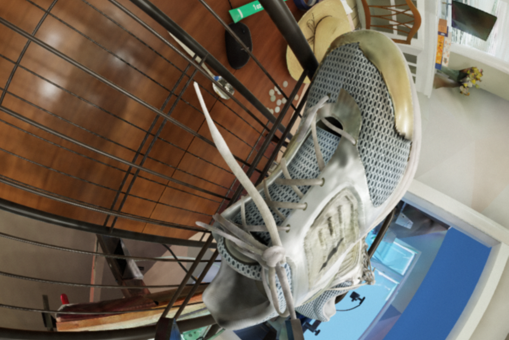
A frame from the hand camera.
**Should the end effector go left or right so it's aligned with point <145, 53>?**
left

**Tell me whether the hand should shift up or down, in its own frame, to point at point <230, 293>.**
down

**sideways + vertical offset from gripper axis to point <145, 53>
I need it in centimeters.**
16 left and 16 up

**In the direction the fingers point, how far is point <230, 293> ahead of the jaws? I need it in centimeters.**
8

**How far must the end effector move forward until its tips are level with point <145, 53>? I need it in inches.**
14

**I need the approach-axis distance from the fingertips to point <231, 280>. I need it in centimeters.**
8

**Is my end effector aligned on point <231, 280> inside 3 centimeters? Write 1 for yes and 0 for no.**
0

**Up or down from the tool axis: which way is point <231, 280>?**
down

